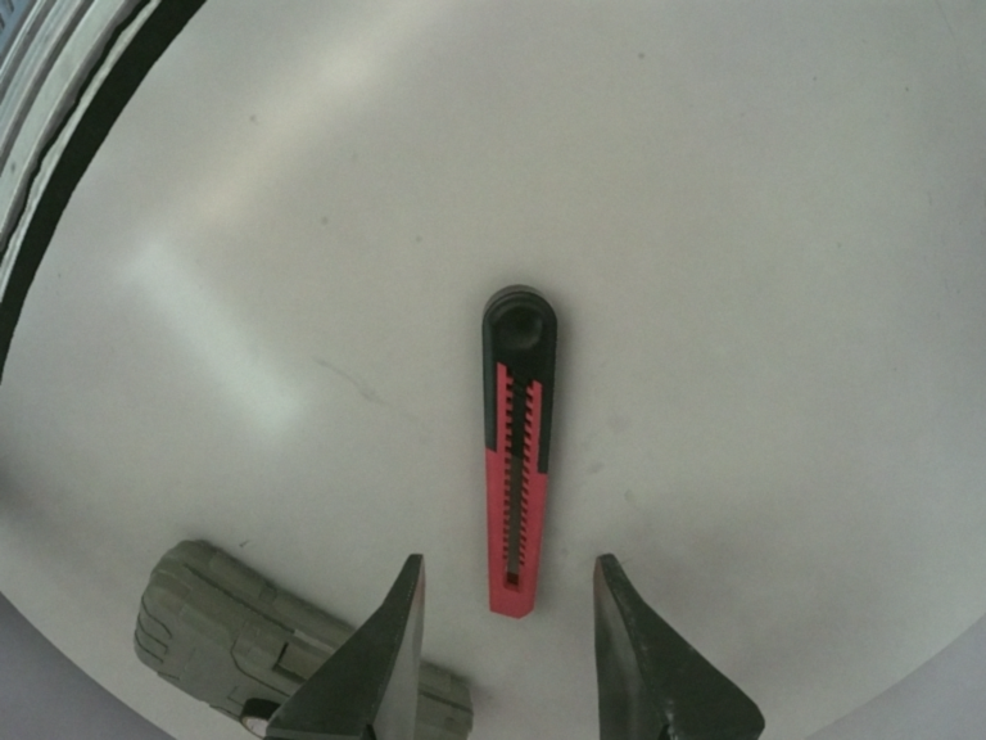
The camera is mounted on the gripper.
Question: How far do I need to slide sideways to line up with pixel column 862, row 693? (Unit: centimeters) Format: JSON Positive means right.
Answer: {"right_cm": 34.3}

Question: How much more forward travel do the fingers need to be level with the red utility knife at column 521, row 326? (Unit: centimeters) Format: JSON
Answer: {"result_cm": 2.6}

Question: Check the wrist cam and decide if the hand goes up or down to aim at the red utility knife at column 521, row 326. Format: JSON
Answer: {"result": "up"}

Question: Robot, how far are your fingertips from the grey tool container at column 222, row 648? (Unit: centimeters) Format: JSON
Answer: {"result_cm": 15.6}

Question: Measure the sideways offset of the red utility knife at column 521, row 326 from the jaws. (Unit: centimeters) Format: JSON Use signs: + is right.
Answer: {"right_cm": 0.5}

Question: How should the TCP move, along its own three axes, to reach pixel column 383, row 505? (Unit: centimeters) Format: JSON Use signs: + is right and down and forward.
Answer: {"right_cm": -5.3, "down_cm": 0.0, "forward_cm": 5.4}

Question: How far to the left or right of where the gripper is pointing is pixel column 741, row 256? (Unit: centimeters) Format: JSON Use signs: + is right.
Answer: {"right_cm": 8.5}

Question: In the eye-in-hand camera, how far vertically is pixel column 741, row 256 from the gripper's approach line? (Unit: centimeters) Format: JSON Positive means down.
Answer: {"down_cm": -10.9}

